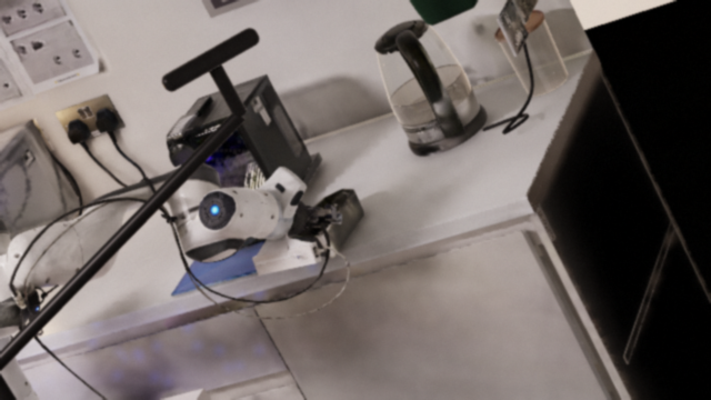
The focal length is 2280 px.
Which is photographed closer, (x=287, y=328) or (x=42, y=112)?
(x=287, y=328)

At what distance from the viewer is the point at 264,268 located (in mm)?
4117

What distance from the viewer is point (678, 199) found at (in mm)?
5914

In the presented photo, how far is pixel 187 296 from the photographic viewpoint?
14.446 ft

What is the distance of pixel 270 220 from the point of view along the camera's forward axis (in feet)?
13.231

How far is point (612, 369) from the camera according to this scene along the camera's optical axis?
4205mm

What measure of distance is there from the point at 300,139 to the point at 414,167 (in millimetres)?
305

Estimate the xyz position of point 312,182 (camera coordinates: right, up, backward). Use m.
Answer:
(-0.087, 0.035, -4.613)

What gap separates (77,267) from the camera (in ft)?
12.803

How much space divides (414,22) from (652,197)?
0.616 m

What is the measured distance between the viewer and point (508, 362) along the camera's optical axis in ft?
13.977

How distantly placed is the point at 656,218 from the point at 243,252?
0.838m

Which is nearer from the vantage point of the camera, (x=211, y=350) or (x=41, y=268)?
(x=41, y=268)

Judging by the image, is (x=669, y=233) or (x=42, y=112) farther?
(x=42, y=112)

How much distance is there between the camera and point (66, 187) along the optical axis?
505.3 centimetres

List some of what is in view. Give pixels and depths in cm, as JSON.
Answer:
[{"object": "socket", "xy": [69, 115], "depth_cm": 498.3}, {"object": "glass kettle", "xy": [428, 113], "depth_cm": 439.8}, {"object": "power plug", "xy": [80, 135], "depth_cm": 497.1}]

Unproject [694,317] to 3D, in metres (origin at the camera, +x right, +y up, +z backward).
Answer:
(0.690, -0.238, -4.632)

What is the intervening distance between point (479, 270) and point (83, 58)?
1170 millimetres
